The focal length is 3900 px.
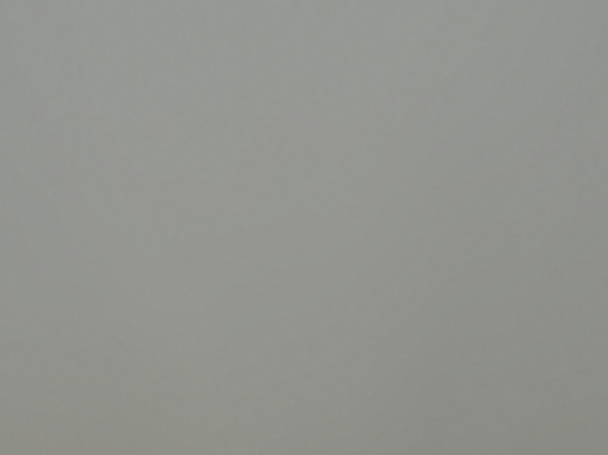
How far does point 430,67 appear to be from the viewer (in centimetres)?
358.4

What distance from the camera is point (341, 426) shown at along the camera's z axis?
12.661 ft

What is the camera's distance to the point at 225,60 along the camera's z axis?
3.65 m

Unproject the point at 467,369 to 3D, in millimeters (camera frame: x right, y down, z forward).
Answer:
(158, 137, 3771)

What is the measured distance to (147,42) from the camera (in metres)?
3.66

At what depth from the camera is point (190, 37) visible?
3.65m

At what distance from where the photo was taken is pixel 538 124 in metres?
3.58

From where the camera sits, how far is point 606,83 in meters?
3.54

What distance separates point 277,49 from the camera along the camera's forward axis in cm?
362.3

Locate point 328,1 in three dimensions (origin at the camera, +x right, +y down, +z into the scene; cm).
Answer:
(2.2, -20.8, 357.6)

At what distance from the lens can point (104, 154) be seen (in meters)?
3.75

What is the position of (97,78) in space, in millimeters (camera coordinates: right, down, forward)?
(-197, -141, 3705)
